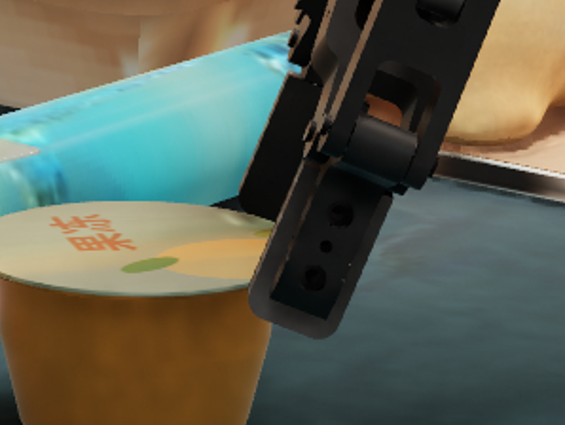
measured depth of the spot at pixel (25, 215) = 0.867 metres
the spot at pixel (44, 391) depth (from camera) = 0.830 metres
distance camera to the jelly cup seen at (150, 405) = 0.823 metres
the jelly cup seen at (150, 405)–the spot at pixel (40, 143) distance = 0.167 metres
